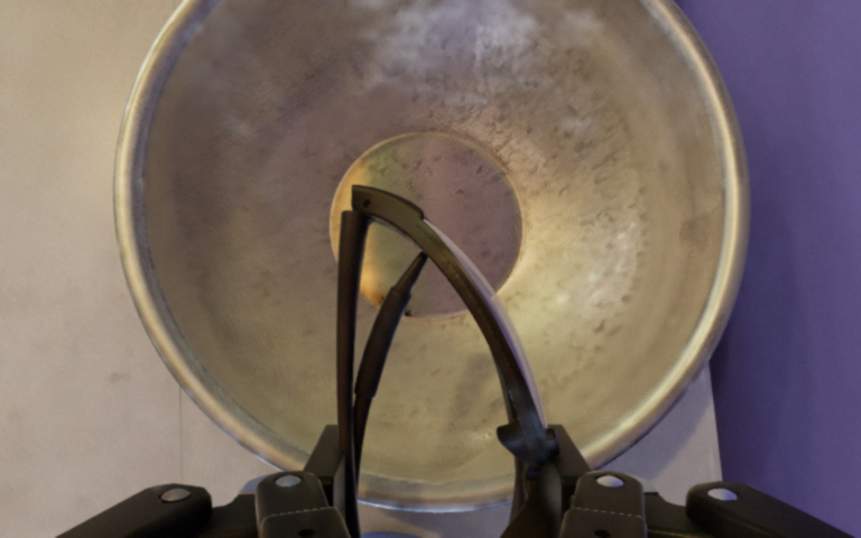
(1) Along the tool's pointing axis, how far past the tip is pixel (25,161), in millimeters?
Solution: Approx. 106 mm.
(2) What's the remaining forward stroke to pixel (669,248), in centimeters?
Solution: 7.3 cm along the approach axis.
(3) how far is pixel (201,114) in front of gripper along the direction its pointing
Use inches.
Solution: That'd be 2.6 in.
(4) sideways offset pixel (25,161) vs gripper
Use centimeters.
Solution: Around 17.1 cm left.
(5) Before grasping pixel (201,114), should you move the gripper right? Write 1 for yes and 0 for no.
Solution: 0
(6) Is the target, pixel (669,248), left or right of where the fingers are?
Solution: Confirmed: right.
